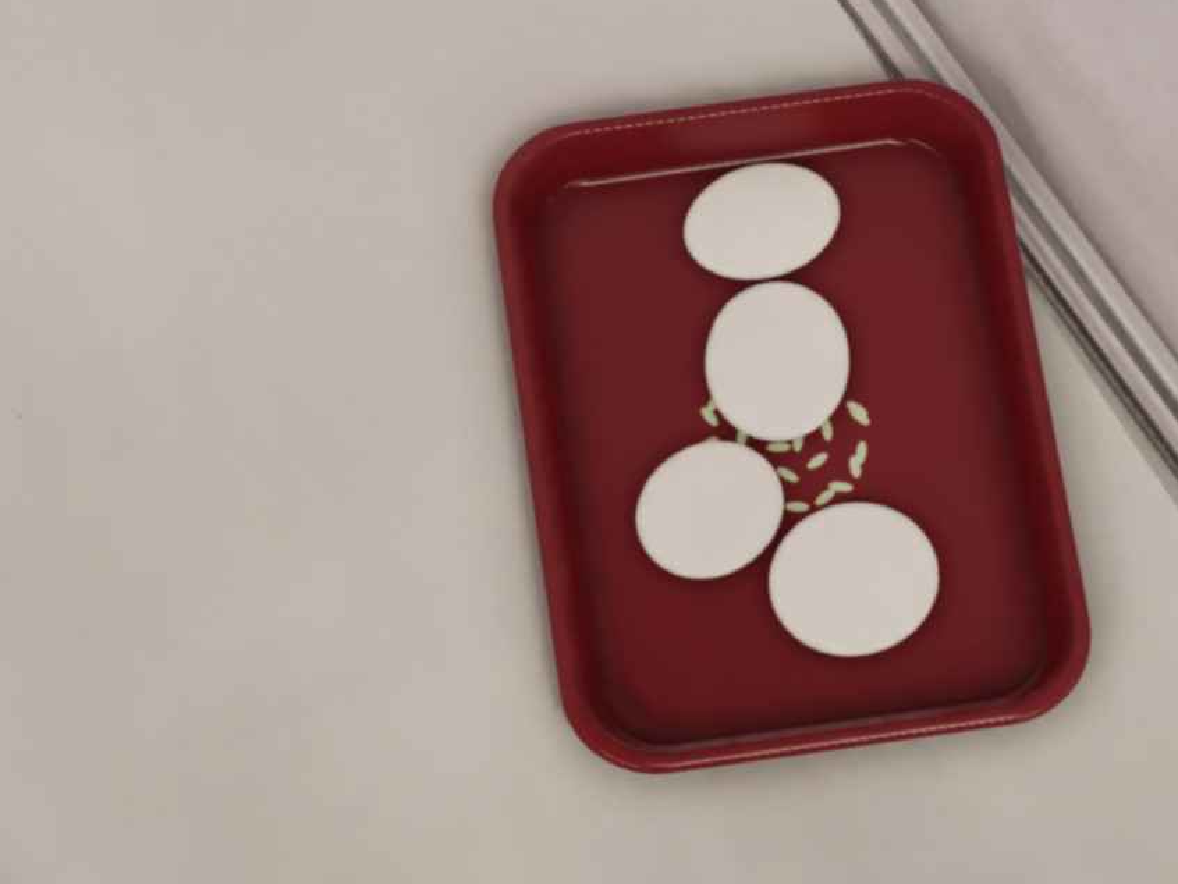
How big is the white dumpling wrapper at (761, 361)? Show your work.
Real size ≈ 5.0 cm
Opposite edges: (704, 361), (849, 361)
Apparent size = 849 - 704 = 145 px
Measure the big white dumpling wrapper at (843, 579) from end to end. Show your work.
Real size ≈ 5.8 cm
Opposite edges: (768, 579), (938, 579)
Apparent size = 938 - 768 = 170 px
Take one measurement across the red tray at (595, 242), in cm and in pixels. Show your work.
Real size ≈ 23.7 cm
Opposite edges: (745, 99), (837, 748)
Apparent size = sqrt((837 - 745)^2 + (748 - 99)^2) = 655 px
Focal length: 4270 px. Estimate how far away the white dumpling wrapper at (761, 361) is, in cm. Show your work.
Depth = focal length * real size / apparent size = 4270 * 5.0 / 145 = 147.2 cm
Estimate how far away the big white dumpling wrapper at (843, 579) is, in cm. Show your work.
Depth = focal length * real size / apparent size = 4270 * 5.8 / 170 = 145.7 cm
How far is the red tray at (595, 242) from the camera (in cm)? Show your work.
Depth = focal length * real size / apparent size = 4270 * 23.7 / 655 = 154.5 cm
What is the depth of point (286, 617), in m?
1.455
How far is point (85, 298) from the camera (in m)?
1.497
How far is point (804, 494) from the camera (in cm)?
146.9
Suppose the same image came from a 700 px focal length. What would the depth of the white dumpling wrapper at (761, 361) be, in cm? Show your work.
Depth = focal length * real size / apparent size = 700 * 5.0 / 145 = 24.1 cm
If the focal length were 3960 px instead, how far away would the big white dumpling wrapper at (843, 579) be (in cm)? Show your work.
Depth = focal length * real size / apparent size = 3960 * 5.8 / 170 = 135.1 cm
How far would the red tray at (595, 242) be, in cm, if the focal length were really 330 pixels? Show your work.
Depth = focal length * real size / apparent size = 330 * 23.7 / 655 = 11.9 cm
